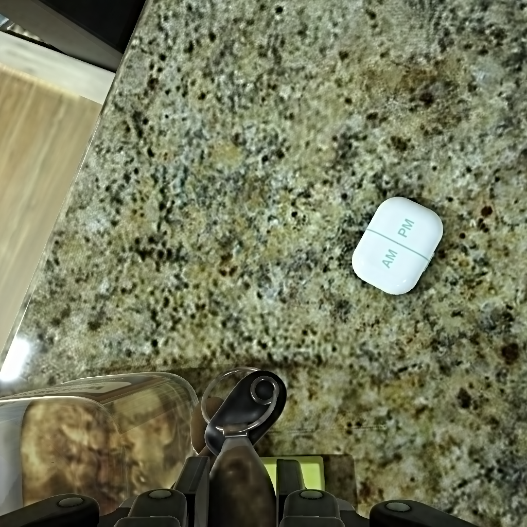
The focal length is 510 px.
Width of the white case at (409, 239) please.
Approx. 4.5 centimetres.

